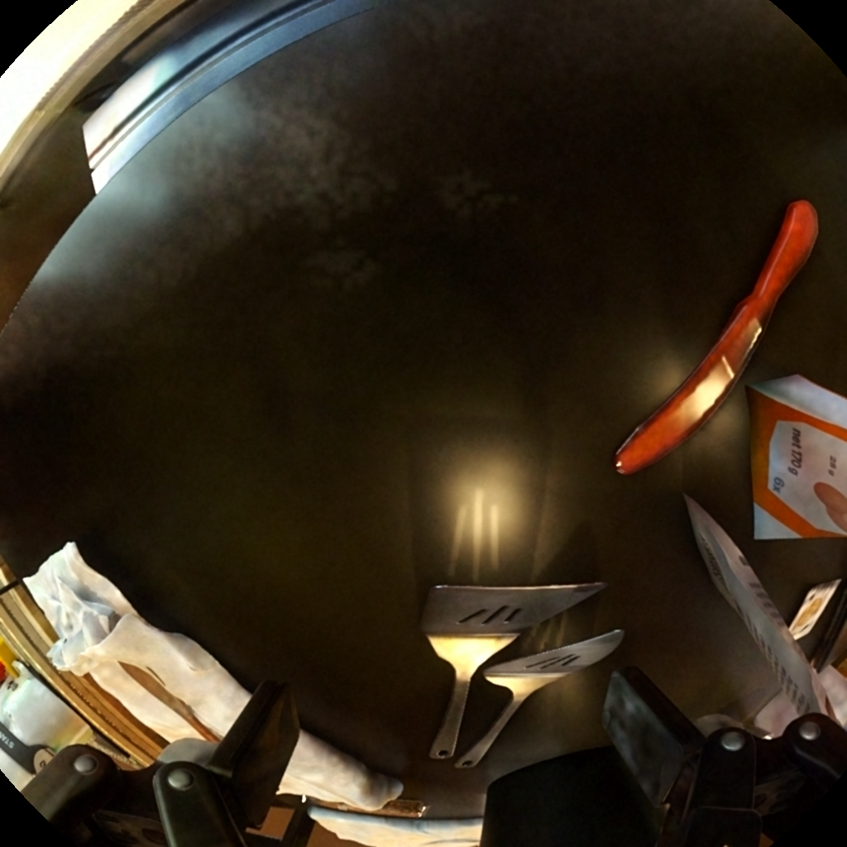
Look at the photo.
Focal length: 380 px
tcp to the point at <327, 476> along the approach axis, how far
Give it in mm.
53
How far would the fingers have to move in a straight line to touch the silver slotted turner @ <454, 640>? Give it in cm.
9.2
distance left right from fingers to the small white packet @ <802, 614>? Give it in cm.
right: 34.1
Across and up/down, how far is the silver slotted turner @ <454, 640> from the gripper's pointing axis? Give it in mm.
right: 8 / down: 33
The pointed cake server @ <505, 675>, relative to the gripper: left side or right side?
right
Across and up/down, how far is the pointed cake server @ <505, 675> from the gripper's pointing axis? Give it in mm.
right: 40 / down: 70
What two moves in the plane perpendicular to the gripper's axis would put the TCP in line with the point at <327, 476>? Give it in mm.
left: 47 / up: 57
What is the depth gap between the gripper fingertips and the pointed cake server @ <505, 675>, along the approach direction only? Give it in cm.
9.9
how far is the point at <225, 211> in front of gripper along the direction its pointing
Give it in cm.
1.5
